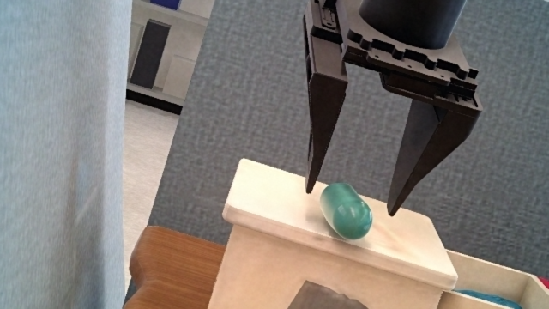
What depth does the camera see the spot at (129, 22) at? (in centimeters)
94.1
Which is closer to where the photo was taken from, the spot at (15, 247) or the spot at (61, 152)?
spot at (15, 247)
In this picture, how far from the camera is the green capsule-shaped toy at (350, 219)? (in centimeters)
55.8
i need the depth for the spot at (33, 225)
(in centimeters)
49.4
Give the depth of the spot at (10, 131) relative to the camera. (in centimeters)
41.9
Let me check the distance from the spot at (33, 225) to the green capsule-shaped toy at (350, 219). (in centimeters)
17.9
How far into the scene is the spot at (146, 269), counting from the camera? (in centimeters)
73.0
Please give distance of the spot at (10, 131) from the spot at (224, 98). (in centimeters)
42.2
